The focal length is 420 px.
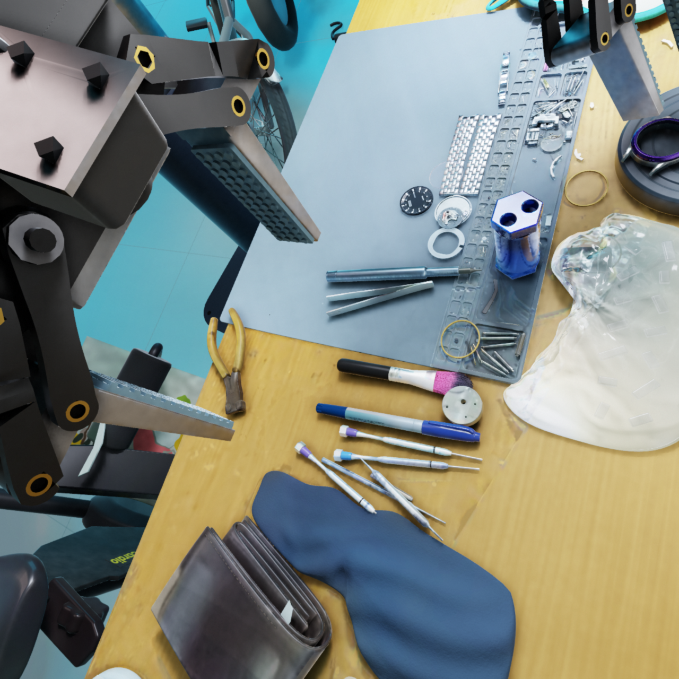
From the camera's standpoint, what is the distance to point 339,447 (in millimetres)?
352

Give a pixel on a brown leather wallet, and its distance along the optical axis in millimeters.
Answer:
(267,603), 302 millimeters

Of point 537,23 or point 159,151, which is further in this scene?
point 537,23

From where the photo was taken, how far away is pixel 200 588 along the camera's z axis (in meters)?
0.32

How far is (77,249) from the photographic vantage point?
110mm

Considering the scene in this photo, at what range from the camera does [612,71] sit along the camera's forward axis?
25.8 cm

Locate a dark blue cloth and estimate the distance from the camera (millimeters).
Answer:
(449, 616), 271 millimeters

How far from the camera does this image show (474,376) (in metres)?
0.33

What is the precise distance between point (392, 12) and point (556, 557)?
0.60 meters

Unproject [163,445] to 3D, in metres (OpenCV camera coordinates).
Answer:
(-0.344, 0.207, 0.825)

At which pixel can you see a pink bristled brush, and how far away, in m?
(423, 381), 0.334 m

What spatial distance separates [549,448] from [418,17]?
1.637 feet

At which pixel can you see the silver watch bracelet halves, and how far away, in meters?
(473, 188), 0.381 meters

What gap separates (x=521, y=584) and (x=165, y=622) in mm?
267

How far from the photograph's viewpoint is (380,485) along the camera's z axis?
32.9cm

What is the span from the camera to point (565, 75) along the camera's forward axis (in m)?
0.39

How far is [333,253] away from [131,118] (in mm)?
347

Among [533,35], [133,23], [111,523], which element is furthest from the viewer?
[111,523]

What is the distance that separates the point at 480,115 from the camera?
0.41 metres

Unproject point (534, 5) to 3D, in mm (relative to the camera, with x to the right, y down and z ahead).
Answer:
(189, -323, 408)

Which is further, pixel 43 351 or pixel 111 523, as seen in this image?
pixel 111 523
